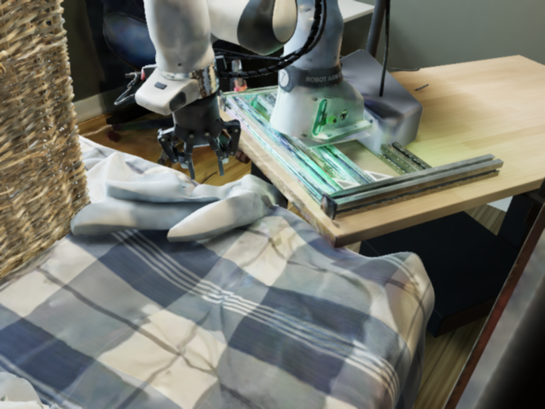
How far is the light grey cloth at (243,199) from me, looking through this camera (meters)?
About 0.92 m

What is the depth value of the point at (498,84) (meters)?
About 1.55 m

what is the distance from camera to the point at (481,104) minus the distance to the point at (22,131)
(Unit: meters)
About 0.69 m

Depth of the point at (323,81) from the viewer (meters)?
About 1.01 m

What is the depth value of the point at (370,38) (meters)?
About 1.49 m

